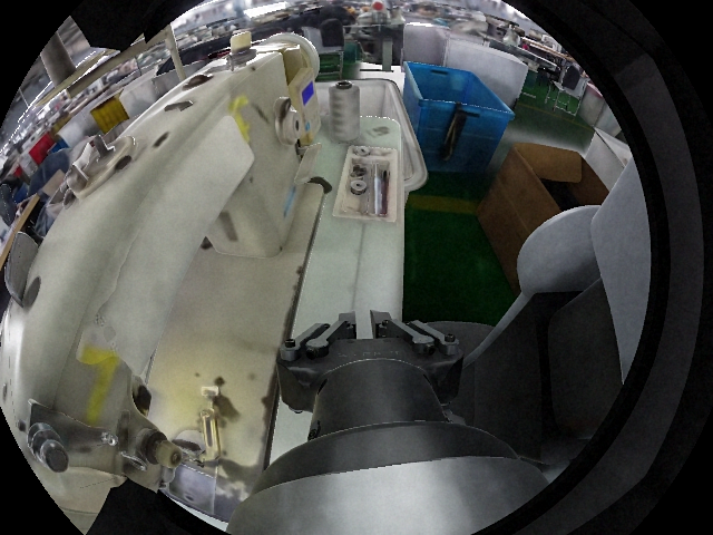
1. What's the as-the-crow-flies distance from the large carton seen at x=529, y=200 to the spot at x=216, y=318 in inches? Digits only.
44.0
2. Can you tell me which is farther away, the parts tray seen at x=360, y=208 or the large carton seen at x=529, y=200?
large carton
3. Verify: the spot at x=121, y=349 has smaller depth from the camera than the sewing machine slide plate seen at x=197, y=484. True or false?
True.
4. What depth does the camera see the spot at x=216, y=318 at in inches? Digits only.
11.3
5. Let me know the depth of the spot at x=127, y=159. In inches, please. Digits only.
4.0
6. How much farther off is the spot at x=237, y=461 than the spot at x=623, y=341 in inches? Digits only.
5.1
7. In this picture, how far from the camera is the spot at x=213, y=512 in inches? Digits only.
6.5
